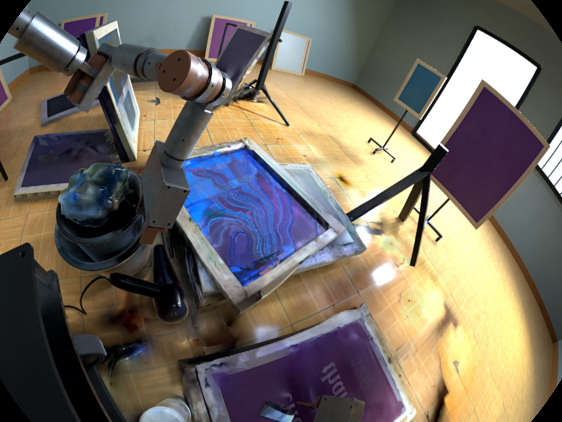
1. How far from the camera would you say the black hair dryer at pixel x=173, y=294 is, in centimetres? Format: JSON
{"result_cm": 50.0}
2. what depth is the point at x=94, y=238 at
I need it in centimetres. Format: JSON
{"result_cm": 35.2}
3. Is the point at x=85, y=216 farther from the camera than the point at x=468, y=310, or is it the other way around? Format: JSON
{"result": "point at x=468, y=310"}
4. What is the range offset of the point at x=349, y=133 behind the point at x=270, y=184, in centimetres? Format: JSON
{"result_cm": 98.7}
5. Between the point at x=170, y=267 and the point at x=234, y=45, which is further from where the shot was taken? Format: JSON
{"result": "point at x=234, y=45"}
